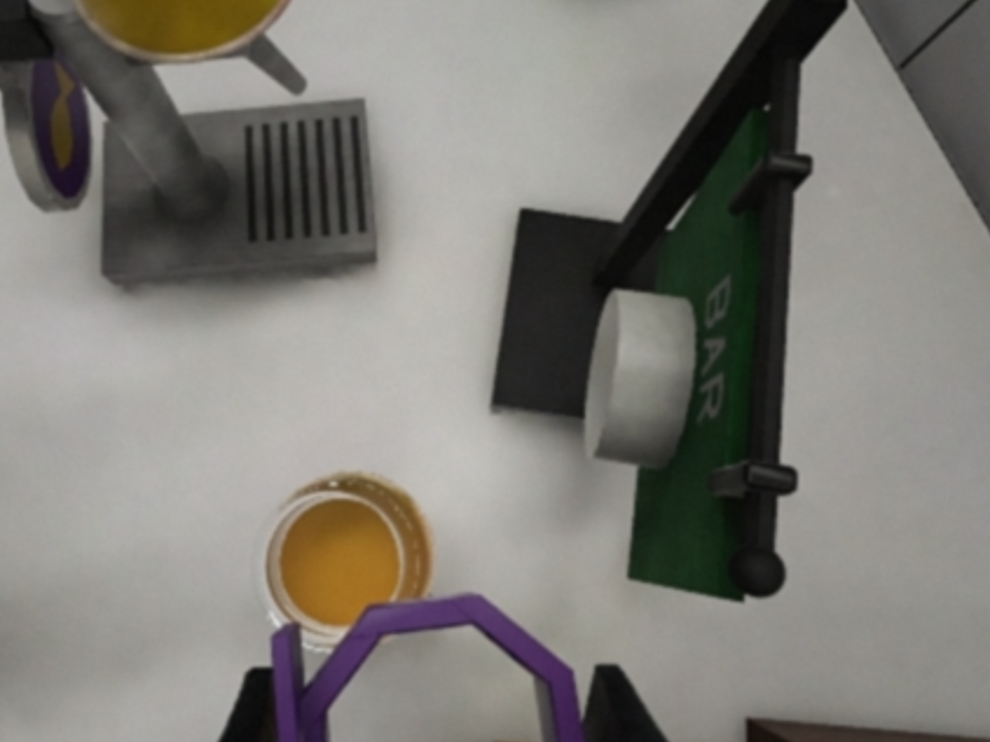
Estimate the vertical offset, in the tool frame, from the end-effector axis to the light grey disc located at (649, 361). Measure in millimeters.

14 millimeters up

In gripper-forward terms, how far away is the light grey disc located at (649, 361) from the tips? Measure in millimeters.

approx. 105 millimeters

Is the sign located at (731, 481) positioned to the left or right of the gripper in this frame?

right

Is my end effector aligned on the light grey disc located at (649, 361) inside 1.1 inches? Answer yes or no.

no

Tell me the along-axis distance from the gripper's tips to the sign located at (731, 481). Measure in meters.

approx. 0.046 meters

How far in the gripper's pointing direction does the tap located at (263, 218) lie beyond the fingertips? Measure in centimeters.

approx. 27.5 centimeters

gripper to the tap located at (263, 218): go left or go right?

left

